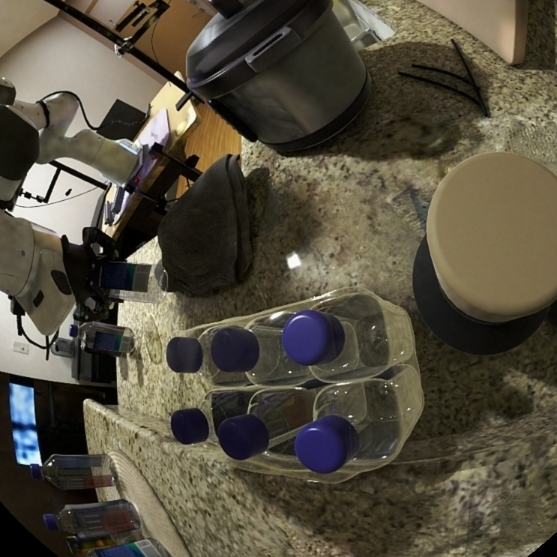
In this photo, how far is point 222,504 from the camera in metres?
0.217

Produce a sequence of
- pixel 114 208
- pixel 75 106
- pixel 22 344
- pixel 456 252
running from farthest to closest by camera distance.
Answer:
pixel 22 344
pixel 114 208
pixel 75 106
pixel 456 252

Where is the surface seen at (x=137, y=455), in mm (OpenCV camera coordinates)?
(-234, 298, 333)

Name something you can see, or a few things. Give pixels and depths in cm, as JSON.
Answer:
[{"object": "water bottle", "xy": [128, 502], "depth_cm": 31.4}, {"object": "cutting board", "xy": [482, 22], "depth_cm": 18.4}, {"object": "grey towel", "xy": [194, 230], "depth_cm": 45.5}, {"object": "pressure cooker lid", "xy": [282, 1], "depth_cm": 18.6}]

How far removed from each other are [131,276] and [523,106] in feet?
2.107

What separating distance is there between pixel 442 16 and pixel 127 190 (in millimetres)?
956

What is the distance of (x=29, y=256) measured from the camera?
0.188 m

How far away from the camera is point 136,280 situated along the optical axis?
38.3cm

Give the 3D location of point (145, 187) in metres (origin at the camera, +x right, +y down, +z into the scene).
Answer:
(-0.437, -0.281, 0.752)

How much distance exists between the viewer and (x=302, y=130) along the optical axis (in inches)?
14.00

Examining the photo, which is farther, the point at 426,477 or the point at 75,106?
the point at 75,106

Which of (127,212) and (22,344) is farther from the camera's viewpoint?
(22,344)

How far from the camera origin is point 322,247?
35.3 centimetres

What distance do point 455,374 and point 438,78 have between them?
0.426 meters

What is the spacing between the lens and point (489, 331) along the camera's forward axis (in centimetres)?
7.0

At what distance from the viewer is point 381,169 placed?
0.320 m

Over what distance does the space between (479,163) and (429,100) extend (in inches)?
14.91

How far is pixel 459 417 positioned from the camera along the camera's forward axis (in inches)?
8.11
